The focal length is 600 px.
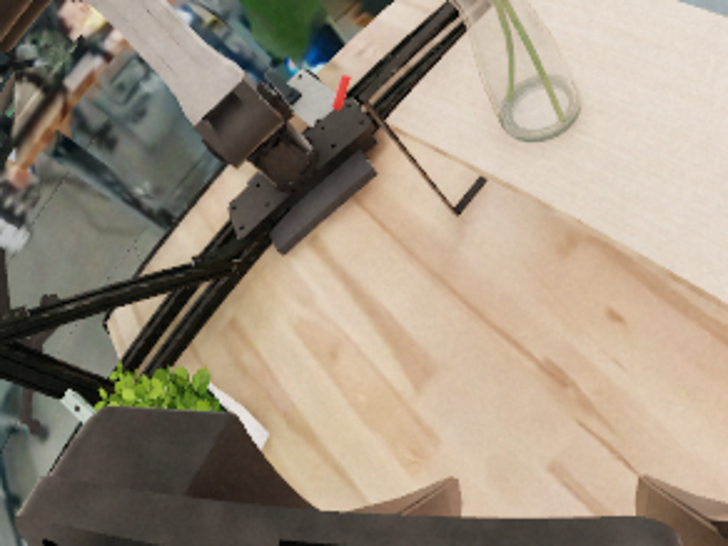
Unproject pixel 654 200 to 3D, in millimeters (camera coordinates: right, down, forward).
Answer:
(165, -44, 313)

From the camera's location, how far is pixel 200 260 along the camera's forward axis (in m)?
0.66

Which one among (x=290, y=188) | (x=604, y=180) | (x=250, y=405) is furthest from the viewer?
(x=290, y=188)

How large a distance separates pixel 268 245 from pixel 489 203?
0.892 ft

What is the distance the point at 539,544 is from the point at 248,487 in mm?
32

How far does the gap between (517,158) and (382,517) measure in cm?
36.3

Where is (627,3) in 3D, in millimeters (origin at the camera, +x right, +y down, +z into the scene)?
(186, -211, 391)

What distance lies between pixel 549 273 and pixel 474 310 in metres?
0.07

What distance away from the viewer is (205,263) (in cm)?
66.2

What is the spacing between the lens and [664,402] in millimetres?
395

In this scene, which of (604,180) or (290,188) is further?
(290,188)

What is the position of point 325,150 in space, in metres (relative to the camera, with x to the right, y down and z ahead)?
(-0.047, -0.136, 0.667)

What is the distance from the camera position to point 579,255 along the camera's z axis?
1.589 ft

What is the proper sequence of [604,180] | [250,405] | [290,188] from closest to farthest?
1. [604,180]
2. [250,405]
3. [290,188]

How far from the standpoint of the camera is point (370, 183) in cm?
65.5

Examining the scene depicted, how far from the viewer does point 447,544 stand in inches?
1.46

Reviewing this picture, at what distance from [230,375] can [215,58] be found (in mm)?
329

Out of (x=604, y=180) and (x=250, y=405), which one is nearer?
(x=604, y=180)

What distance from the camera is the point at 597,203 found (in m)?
0.33

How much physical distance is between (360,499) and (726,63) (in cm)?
45.4

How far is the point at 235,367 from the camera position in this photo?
65.0 centimetres

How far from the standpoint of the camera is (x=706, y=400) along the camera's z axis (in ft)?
1.24
